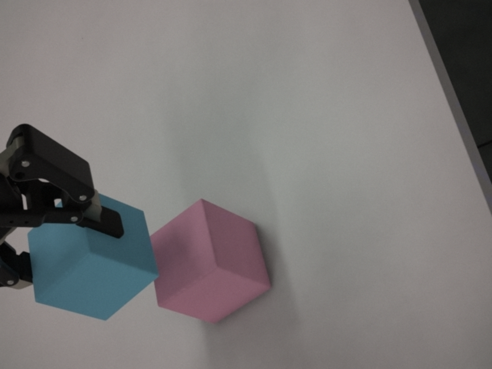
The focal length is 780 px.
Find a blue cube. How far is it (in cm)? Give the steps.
Position in the image: (96, 264)
Opposite edges: (32, 273), (151, 244)
Apparent size = √((151 - 32)² + (273 - 244)²) = 122 px
True size ≈ 8.3 cm
Depth = focal length × true size / apparent size = 780 × 8.3 / 122 = 53.1 cm
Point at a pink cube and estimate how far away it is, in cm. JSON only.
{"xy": [196, 264], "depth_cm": 55.0}
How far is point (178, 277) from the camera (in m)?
0.558
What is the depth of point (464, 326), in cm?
46.7
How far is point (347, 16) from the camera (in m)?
0.622
